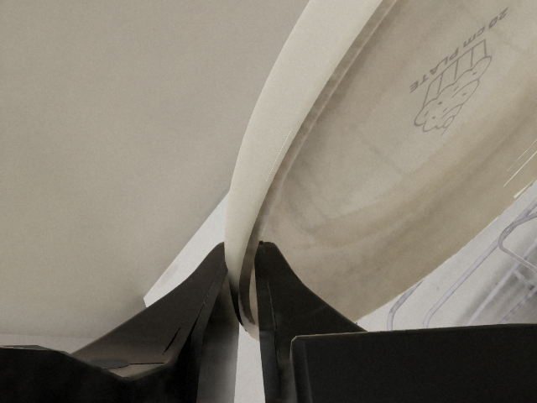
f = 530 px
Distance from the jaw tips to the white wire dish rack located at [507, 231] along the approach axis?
7.6 centimeters
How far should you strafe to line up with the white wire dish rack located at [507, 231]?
Right by 13.1 centimeters
